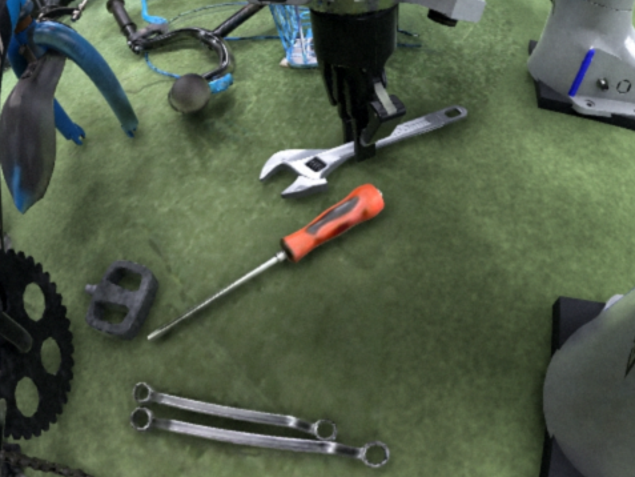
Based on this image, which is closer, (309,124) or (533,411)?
(533,411)

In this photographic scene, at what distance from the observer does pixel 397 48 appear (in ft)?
1.888

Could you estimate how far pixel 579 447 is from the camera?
0.713ft

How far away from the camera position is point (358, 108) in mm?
376

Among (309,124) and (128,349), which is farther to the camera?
(309,124)

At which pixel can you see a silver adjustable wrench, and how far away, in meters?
(313,177), 0.411 meters

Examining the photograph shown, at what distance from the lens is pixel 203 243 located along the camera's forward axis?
0.400 m

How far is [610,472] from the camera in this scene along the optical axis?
0.632ft

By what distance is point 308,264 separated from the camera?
14.69 inches

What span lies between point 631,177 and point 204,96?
19.57 inches

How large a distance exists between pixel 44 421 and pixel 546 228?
494mm

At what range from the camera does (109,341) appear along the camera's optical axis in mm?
346

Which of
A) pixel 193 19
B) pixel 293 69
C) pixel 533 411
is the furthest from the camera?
pixel 193 19

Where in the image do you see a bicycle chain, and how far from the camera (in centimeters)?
(55, 469), 24.2 centimeters

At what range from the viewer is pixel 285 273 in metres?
0.370

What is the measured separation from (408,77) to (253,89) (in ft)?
0.710

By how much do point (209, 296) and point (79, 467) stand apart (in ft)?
0.663

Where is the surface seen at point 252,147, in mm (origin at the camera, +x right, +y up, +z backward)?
(-78, 107, -473)

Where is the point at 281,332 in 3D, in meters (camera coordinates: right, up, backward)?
(-0.030, -0.079, -0.338)

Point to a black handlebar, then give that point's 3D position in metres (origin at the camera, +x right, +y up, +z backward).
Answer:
(183,96), at (-0.136, 0.140, -0.379)
